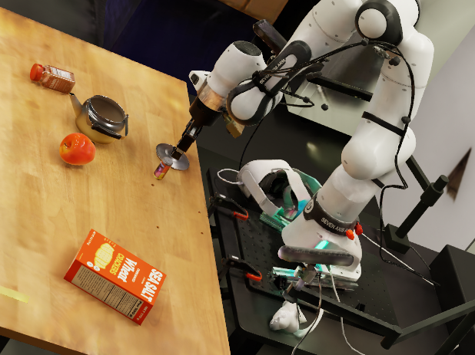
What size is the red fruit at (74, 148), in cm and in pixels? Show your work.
True span ≈ 8.7 cm
Edges: (59, 148), (95, 148)
Apparent span = 95 − 59 = 36 px
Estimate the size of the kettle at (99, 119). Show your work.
True span ≈ 12.8 cm
Edges: (75, 117), (128, 122)
Apparent span = √((128 − 75)² + (122 − 117)²) = 53 px
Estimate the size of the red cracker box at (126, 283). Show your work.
True span ≈ 19.8 cm
Edges: (76, 253), (155, 301)
Apparent span = √((155 − 76)² + (301 − 253)²) = 92 px
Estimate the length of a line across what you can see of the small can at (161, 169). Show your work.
True span ≈ 6.1 cm
Edges: (156, 178), (169, 158)
Apparent span = √((169 − 156)² + (178 − 158)²) = 24 px
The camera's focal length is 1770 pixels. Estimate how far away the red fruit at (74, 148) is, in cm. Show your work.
Distance = focal length × true span ÷ apparent span = 1770 × 8.7 ÷ 36 = 427.7 cm
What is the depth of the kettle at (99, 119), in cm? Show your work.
Distance = focal length × true span ÷ apparent span = 1770 × 12.8 ÷ 53 = 427.5 cm
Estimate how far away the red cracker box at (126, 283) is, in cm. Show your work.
Distance = focal length × true span ÷ apparent span = 1770 × 19.8 ÷ 92 = 380.9 cm
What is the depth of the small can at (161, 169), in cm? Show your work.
Distance = focal length × true span ÷ apparent span = 1770 × 6.1 ÷ 24 = 449.9 cm
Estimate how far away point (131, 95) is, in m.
4.551
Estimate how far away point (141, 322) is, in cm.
385.1
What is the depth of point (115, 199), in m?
4.163
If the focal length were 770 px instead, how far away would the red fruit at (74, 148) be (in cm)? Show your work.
Distance = focal length × true span ÷ apparent span = 770 × 8.7 ÷ 36 = 186.1 cm
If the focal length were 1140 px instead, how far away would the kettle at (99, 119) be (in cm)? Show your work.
Distance = focal length × true span ÷ apparent span = 1140 × 12.8 ÷ 53 = 275.3 cm
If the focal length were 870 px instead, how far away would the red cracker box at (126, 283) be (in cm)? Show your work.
Distance = focal length × true span ÷ apparent span = 870 × 19.8 ÷ 92 = 187.2 cm
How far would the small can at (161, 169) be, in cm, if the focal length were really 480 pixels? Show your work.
Distance = focal length × true span ÷ apparent span = 480 × 6.1 ÷ 24 = 122.0 cm
